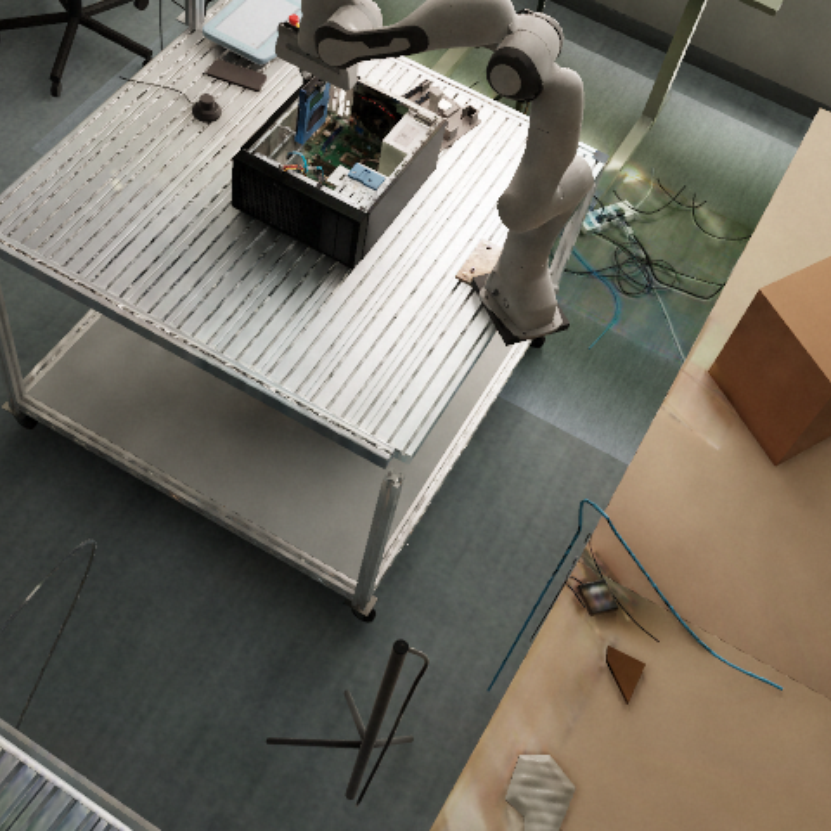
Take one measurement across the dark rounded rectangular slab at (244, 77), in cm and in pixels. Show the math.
Real size ≈ 15.5 cm
Opposite edges: (209, 66), (263, 83)
Apparent size = sqrt((263 - 209)^2 + (83 - 66)^2) = 57 px
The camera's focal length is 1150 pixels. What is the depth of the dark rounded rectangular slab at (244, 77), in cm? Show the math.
Distance from the camera = focal length * real size / apparent size = 1150 * 15.5 / 57 = 312.7 cm
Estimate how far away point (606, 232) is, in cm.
423.2
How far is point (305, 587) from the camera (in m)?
3.281
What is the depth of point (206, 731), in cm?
301.7
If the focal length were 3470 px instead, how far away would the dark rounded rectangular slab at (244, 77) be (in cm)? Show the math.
Distance from the camera = focal length * real size / apparent size = 3470 * 15.5 / 57 = 943.6 cm
